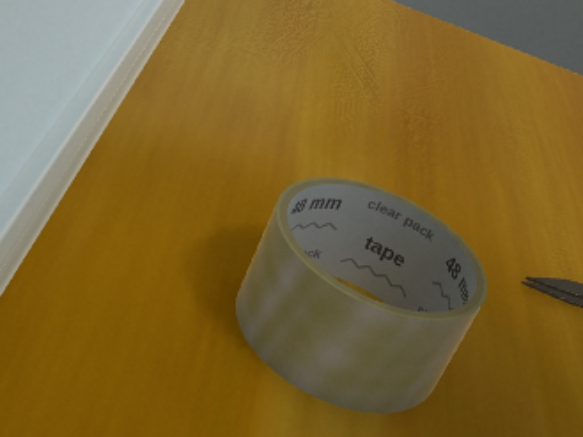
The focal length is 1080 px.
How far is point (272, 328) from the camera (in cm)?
38.8
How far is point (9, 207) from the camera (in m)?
0.159
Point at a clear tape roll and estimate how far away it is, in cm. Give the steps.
Location: (334, 333)
Endpoints: (257, 245), (458, 346)
Size in pixels = √((458 − 257)² + (346 − 245)²) = 225 px
True size ≈ 8.2 cm
Distance from the camera = focal length × true size / size in pixels = 1080 × 8.2 / 225 = 39.4 cm
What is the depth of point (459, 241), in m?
0.427
